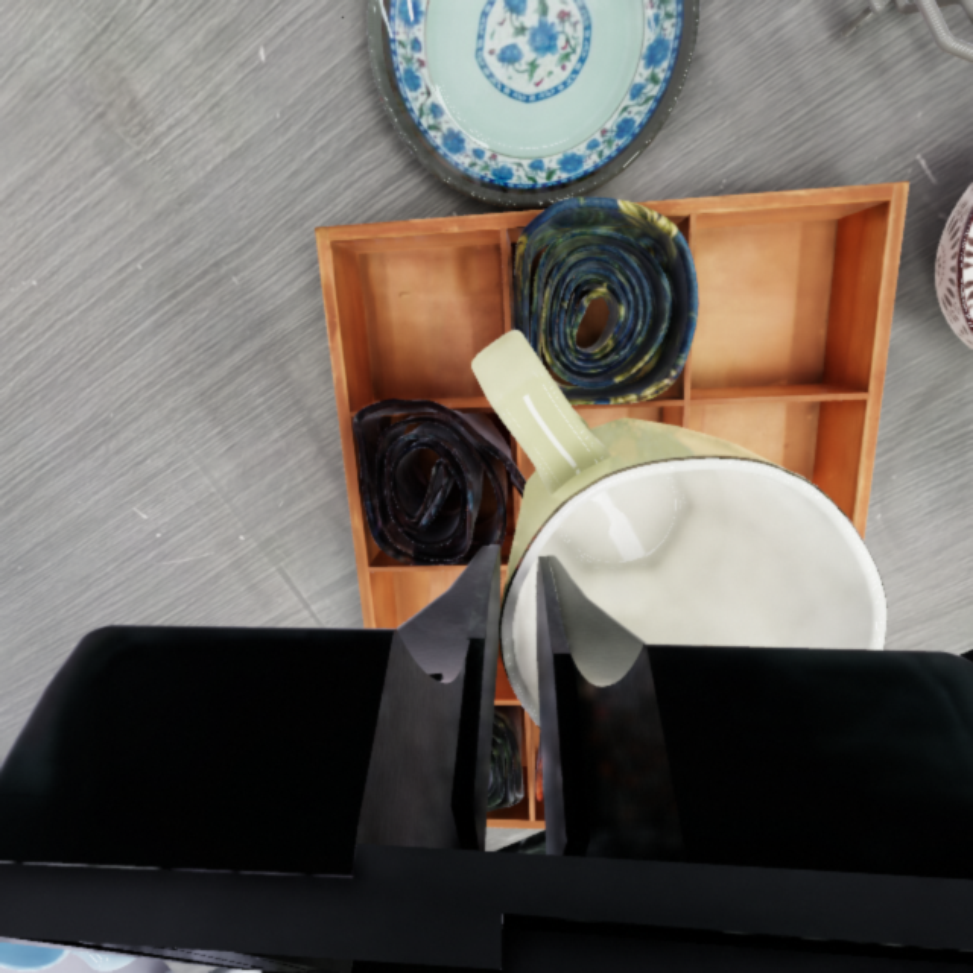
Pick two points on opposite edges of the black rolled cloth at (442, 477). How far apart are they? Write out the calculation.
Physical size ≈ 8.6 cm
Opposite edges: (432, 401), (454, 563)
Size in the image = √((454 - 432)² + (563 - 401)²) = 163 px
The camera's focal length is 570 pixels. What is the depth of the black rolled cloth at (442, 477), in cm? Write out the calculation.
Distance from the camera = focal length · physical size / size in the image = 570 · 8.6 / 163 = 30.1 cm
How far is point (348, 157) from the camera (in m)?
0.30
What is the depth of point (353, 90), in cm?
29.5
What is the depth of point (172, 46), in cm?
29.6
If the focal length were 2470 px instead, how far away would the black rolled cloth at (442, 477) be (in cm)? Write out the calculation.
Distance from the camera = focal length · physical size / size in the image = 2470 · 8.6 / 163 = 130.3 cm
